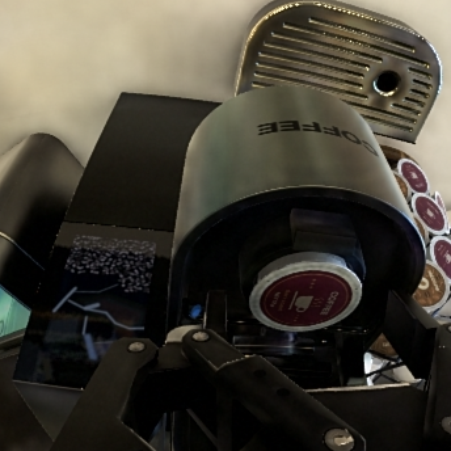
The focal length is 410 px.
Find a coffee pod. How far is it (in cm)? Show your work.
Pixel: (283, 298)
Endpoints: (252, 291), (361, 291)
Size in the image = 361 - 252 = 109 px
Real size ~ 4.9 cm
Distance = focal length * real size / size in the image = 410 * 4.9 / 109 = 18.4 cm
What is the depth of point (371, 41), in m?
0.323
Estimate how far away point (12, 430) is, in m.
0.359
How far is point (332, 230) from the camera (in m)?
0.167
